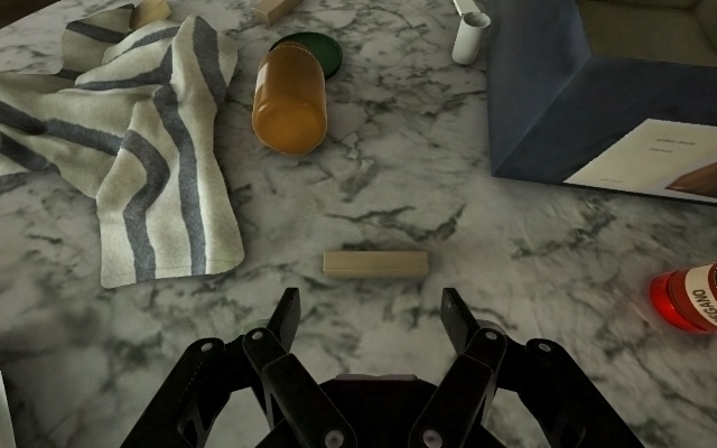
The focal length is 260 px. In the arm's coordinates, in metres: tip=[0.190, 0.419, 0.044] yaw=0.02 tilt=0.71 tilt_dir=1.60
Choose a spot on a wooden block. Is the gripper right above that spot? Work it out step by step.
Wooden block: pixel (382, 267)
Where the gripper would land: (367, 297)
Gap right in the picture ~ 0.011 m
Gap up in the picture ~ 0.017 m
Picture right, in the arm's axes = (cos(yaw), sin(yaw)) = (cos(0.02), sin(0.02)) = (1.000, 0.020)
Picture up, in the arm's axes = (-sin(yaw), cos(yaw)) = (-0.020, 1.000)
Move = gap right * picture right + gap up * picture up = 0.011 * (1.000, 0.020) + 0.017 * (-0.020, 1.000) = (0.011, 0.017) m
Target = tip + move = (0.190, 0.419) + (0.011, 0.017) = (0.201, 0.436) m
Length of the move = sqrt(0.011**2 + 0.017**2) = 0.02025 m
Lined up (within 0.02 m)? 0.02025 >= 0.02, so no
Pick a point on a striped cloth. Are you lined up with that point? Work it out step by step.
Striped cloth: pixel (155, 123)
Where the gripper would land: (367, 297)
Gap right in the picture ~ -0.184 m
Gap up in the picture ~ 0.143 m
Picture right, in the arm's axes = (cos(yaw), sin(yaw)) = (cos(0.02), sin(0.02)) = (1.000, 0.020)
Picture up, in the arm's axes = (-sin(yaw), cos(yaw)) = (-0.020, 1.000)
Move = gap right * picture right + gap up * picture up = -0.184 * (1.000, 0.020) + 0.143 * (-0.020, 1.000) = (-0.187, 0.139) m
Target = tip + move = (0.190, 0.419) + (-0.187, 0.139) = (0.003, 0.558) m
Length of the move = sqrt((-0.187)**2 + 0.139**2) = 0.233 m
Lined up (within 0.02 m)? 0.233 >= 0.02, so no
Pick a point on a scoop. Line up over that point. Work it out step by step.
Scoop: pixel (472, 17)
Where the gripper would land: (367, 297)
Gap right in the picture ~ 0.115 m
Gap up in the picture ~ 0.288 m
Picture right, in the arm's axes = (cos(yaw), sin(yaw)) = (cos(0.02), sin(0.02)) = (1.000, 0.020)
Picture up, in the arm's axes = (-sin(yaw), cos(yaw)) = (-0.020, 1.000)
Move = gap right * picture right + gap up * picture up = 0.115 * (1.000, 0.020) + 0.288 * (-0.020, 1.000) = (0.109, 0.290) m
Target = tip + move = (0.190, 0.419) + (0.109, 0.290) = (0.299, 0.709) m
Length of the move = sqrt(0.109**2 + 0.290**2) = 0.310 m
Lined up already (within 0.02 m)? 0.310 >= 0.02, so no
